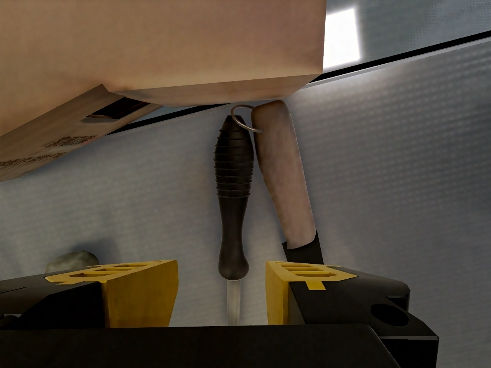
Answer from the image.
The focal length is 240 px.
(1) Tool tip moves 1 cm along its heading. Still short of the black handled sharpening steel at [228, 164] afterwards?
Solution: Yes
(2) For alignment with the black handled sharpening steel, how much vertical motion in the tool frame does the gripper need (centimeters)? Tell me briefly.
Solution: 5.2 cm up in the wrist view.
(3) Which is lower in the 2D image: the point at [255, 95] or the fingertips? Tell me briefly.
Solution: In the 2D image, the fingertips appear lower than the point at [255, 95].
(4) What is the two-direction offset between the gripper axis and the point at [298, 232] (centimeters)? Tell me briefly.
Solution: You'd go 4.5 cm right and 0.9 cm up.
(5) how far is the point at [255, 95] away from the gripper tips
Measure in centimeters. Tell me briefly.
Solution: I estimate 9.0 cm.
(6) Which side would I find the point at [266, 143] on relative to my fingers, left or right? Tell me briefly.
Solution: The answer is right.
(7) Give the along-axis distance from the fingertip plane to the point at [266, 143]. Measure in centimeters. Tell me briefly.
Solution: 2.6 cm more.
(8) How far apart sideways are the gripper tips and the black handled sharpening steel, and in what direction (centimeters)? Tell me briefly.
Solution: Best guess: 0.2 cm right.
